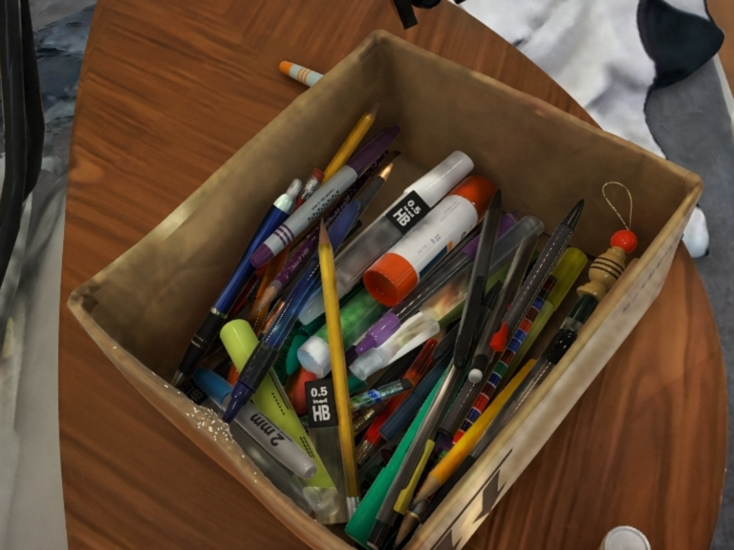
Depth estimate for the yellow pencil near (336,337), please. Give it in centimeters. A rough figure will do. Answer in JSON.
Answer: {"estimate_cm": 37}
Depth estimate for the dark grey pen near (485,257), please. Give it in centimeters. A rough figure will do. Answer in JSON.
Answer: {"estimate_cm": 39}
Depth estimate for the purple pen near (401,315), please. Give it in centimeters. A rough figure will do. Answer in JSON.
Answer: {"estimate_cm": 38}
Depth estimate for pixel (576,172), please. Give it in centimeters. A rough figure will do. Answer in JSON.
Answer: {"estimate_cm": 39}
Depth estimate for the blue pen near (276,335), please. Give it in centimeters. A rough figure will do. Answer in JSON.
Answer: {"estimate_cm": 37}
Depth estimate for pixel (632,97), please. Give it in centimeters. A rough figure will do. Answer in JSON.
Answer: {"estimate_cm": 109}
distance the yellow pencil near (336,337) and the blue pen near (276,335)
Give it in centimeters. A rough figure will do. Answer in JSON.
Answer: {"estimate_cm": 3}
